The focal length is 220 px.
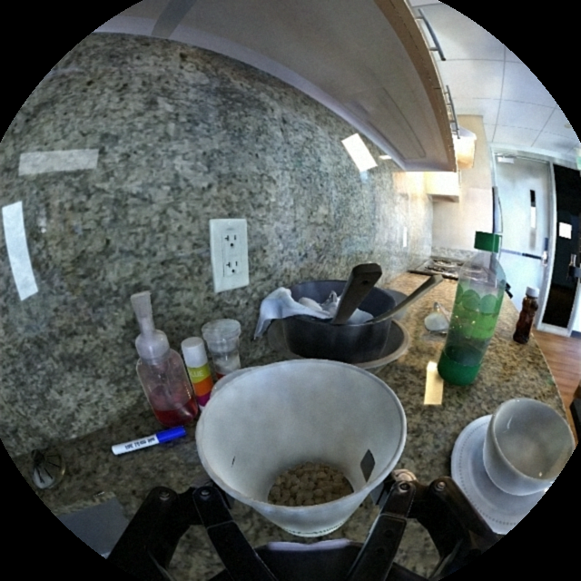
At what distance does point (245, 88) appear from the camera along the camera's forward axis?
280 mm

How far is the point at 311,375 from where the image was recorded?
12.3 centimetres

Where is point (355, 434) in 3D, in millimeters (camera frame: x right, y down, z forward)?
(39, 87, 113)

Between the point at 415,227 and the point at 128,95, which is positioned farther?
the point at 415,227

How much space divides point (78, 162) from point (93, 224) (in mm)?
84

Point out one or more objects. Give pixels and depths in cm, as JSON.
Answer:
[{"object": "green soda bottle", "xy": [478, 290], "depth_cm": 23.8}, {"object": "white paper cup", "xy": [316, 398], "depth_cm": 12.6}, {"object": "honey bottle", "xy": [526, 320], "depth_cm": 33.0}, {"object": "soap pump bottle", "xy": [172, 395], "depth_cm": 22.8}]

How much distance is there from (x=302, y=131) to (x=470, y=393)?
1.976 ft

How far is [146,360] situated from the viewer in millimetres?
217

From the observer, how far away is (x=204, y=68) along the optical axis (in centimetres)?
21.5

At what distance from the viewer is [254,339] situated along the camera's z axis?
399 millimetres

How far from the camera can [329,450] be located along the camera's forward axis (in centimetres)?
13.2

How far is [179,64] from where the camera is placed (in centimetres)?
18.5

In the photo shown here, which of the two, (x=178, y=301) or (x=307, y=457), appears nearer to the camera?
(x=307, y=457)

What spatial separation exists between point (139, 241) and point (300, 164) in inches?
13.70

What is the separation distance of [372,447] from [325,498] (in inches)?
2.35

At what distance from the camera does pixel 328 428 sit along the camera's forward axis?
0.419ft

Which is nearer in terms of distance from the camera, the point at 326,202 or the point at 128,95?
the point at 128,95

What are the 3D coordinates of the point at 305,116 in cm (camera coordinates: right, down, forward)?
(3.4, -39.3, 40.2)
